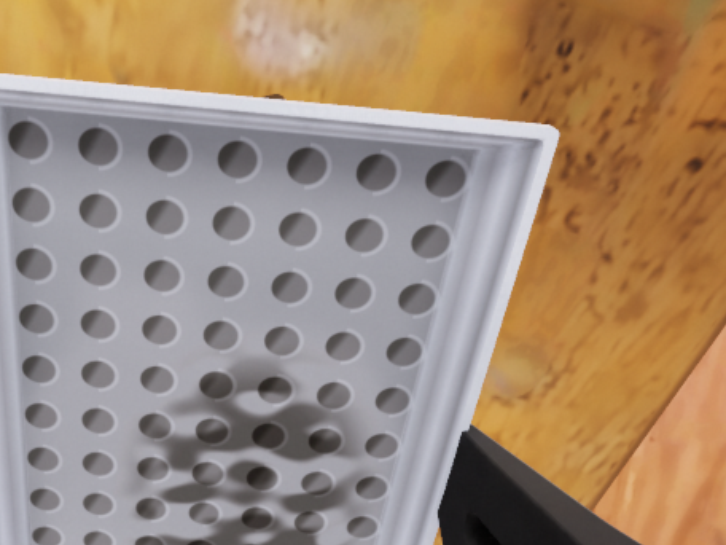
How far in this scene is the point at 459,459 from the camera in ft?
0.355

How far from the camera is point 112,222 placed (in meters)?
0.089

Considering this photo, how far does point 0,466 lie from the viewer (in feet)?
0.337

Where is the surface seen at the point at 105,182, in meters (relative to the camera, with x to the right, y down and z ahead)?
(-0.039, -0.013, 0.086)

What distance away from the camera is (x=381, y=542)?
0.428 ft

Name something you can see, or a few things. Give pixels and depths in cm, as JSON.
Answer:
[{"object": "grey perforated tray", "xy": [196, 319], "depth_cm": 10.0}]

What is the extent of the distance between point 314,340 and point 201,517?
47mm

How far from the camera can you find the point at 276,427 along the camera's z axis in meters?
0.114

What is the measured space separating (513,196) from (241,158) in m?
0.039

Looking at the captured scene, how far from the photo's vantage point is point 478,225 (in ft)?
0.315

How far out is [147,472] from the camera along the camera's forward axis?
115mm

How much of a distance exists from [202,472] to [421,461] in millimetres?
40

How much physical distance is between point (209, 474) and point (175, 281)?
0.042 meters

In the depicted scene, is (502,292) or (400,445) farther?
(400,445)

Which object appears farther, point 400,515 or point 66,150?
point 400,515

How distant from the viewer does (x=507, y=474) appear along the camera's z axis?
9.4 centimetres

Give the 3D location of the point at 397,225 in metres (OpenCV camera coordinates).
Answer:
(0.004, -0.008, 0.098)
